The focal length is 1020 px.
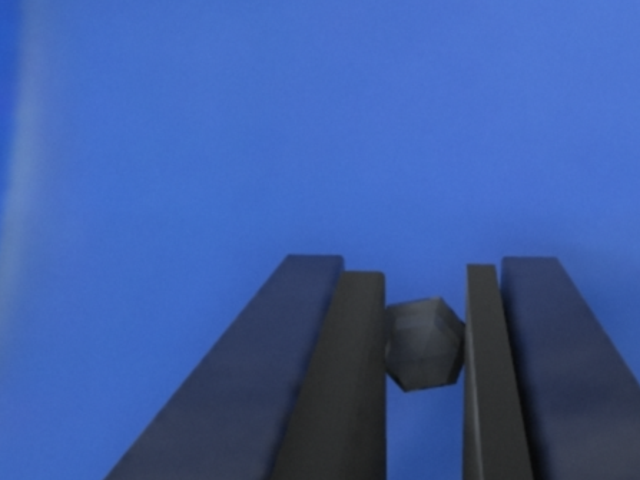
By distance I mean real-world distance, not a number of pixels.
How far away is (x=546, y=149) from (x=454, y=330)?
1.43 inches

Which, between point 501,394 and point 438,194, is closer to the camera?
point 501,394

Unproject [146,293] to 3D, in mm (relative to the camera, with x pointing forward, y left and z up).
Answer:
(103, 17, -5)

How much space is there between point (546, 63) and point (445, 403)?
1.42 inches

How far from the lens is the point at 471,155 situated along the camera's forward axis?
102 millimetres

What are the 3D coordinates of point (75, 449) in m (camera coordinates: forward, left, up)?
(0.100, 0.023, -0.020)

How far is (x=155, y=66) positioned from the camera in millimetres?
108

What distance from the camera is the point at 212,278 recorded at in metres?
0.102

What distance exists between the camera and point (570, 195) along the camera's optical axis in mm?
100

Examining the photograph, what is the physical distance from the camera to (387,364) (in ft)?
0.231

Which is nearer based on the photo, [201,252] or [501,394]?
[501,394]

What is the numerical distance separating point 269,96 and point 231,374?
2.32 inches

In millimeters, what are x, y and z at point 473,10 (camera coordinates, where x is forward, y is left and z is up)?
(106, -16, 24)

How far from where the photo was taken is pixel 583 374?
5.0 centimetres

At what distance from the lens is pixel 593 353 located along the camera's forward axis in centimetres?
5.2

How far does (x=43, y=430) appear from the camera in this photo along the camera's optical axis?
101 millimetres

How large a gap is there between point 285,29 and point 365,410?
0.204 ft

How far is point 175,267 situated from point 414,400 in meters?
0.027

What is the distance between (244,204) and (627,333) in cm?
4.0

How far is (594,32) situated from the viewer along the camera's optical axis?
104 millimetres
